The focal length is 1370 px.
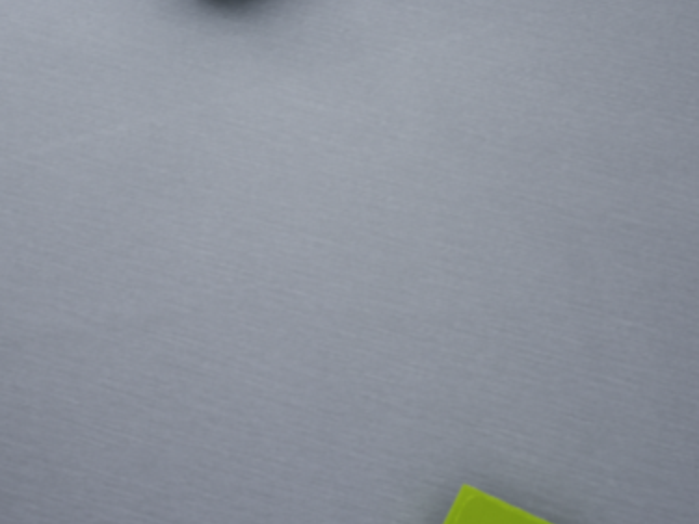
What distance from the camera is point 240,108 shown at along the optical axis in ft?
1.208

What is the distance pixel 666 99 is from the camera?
363 mm

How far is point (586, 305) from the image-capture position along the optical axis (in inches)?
13.09

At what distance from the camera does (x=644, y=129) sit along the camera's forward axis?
35.8 cm

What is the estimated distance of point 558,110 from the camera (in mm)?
363

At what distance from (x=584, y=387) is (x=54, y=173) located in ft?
0.482

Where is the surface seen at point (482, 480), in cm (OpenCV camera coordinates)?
(3.0, 4.9, 31.1)

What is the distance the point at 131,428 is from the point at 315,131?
0.093 meters

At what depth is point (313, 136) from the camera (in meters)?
0.362

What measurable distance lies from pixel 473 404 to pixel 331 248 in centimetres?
5.5

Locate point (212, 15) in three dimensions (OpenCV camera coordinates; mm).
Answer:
(-38, -69, 385)

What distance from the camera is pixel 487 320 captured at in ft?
1.089

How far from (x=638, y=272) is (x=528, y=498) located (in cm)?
6.5

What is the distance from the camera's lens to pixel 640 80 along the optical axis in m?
0.366

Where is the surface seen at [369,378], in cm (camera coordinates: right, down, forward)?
(0.5, 2.7, 32.6)

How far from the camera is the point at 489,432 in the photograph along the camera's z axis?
317 mm

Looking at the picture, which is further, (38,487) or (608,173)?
(608,173)

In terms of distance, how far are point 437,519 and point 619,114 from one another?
12.2 cm

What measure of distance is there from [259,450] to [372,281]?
0.167ft
